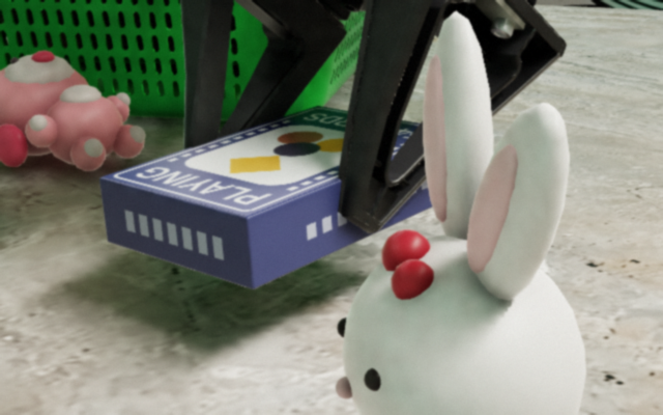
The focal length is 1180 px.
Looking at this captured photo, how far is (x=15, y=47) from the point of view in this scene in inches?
21.85

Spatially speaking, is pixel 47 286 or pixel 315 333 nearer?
pixel 315 333

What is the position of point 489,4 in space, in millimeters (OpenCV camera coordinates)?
(43, -55, 321)

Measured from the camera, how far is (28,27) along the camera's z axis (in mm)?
548

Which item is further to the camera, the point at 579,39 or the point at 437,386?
the point at 579,39

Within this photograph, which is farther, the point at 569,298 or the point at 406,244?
the point at 569,298

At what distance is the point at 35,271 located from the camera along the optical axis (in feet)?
1.244

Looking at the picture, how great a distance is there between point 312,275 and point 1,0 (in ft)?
0.830

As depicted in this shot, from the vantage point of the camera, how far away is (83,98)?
47.6 cm

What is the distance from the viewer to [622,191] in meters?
0.453

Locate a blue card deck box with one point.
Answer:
(280, 225)

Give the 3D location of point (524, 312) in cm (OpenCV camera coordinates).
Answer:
(2.4, 1.3, 14.6)

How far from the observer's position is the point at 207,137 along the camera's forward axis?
356mm

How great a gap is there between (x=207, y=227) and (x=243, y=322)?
0.154 feet

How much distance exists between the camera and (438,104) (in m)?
0.156

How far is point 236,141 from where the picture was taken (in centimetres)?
35.6

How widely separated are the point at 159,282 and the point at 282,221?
82mm

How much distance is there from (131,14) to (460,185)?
1.322 ft
